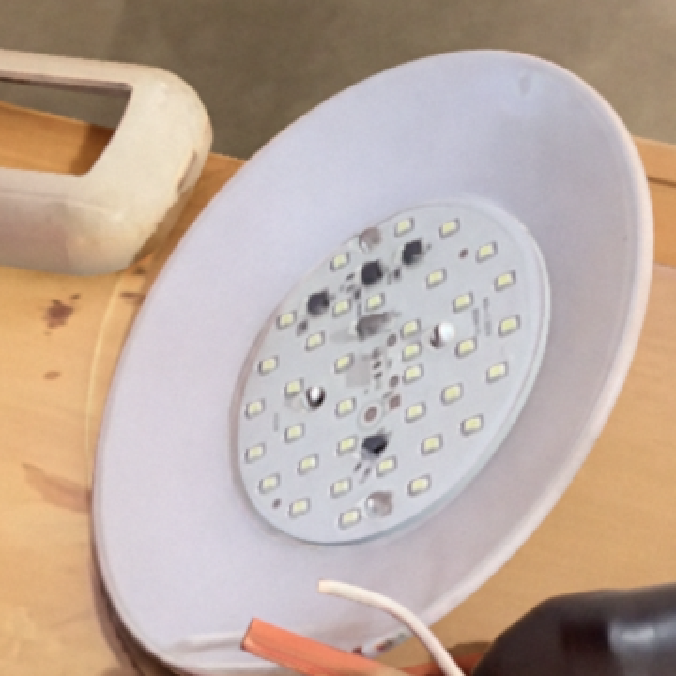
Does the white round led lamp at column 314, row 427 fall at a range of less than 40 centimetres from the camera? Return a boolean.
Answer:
false
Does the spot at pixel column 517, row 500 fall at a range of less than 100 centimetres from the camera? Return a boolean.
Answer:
true
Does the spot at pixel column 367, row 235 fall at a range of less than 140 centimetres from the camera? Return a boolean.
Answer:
true
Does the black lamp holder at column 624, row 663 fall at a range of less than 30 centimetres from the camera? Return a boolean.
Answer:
false
